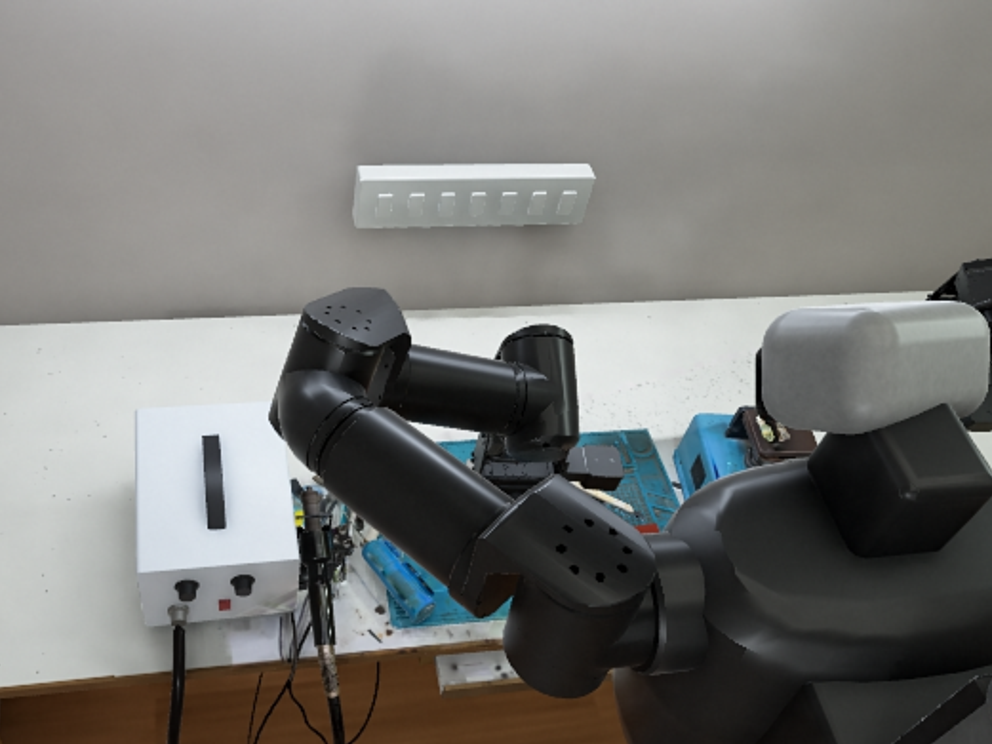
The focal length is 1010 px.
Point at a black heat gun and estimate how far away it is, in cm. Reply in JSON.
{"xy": [318, 588], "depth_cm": 120.1}
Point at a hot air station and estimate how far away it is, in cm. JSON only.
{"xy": [200, 535], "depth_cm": 119.1}
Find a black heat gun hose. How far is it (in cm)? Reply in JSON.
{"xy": [178, 693], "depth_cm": 119.8}
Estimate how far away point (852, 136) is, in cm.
154.6
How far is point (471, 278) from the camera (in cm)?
164.3
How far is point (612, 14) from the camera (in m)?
1.314
